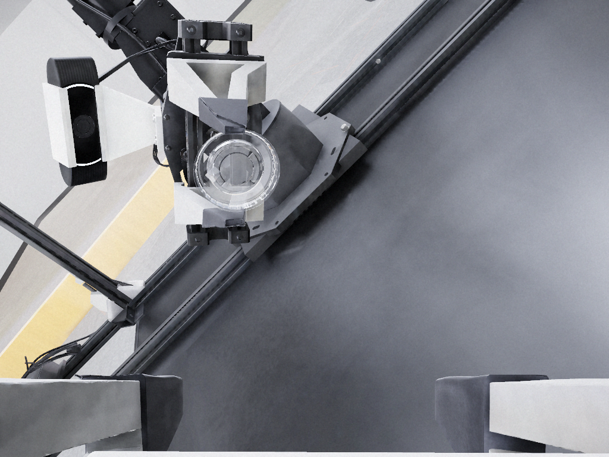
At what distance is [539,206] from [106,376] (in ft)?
1.10

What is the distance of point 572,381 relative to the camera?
0.08 metres

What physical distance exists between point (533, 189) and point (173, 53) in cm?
27.1

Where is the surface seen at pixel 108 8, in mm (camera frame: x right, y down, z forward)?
(-172, -194, 441)

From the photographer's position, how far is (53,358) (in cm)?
75.9

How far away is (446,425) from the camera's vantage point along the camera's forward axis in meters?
0.12

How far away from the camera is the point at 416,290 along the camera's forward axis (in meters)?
0.39

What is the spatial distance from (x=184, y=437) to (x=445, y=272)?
29.5 centimetres

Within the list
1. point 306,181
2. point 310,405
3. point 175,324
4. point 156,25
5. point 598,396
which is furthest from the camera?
point 175,324

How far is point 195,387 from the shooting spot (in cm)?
52.4

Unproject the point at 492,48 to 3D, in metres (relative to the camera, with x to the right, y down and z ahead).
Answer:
(0.207, -0.199, 0.554)

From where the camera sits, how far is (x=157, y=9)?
1.429 ft

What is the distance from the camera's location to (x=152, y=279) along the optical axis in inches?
30.66

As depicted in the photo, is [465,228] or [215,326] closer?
[465,228]

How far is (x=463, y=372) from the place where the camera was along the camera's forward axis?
1.032 ft

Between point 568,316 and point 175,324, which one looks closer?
point 568,316

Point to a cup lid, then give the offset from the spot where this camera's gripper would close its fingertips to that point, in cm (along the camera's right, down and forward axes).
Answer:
[245,184], offset (-3.4, -7.1, 15.7)

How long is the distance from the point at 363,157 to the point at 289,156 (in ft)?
0.30
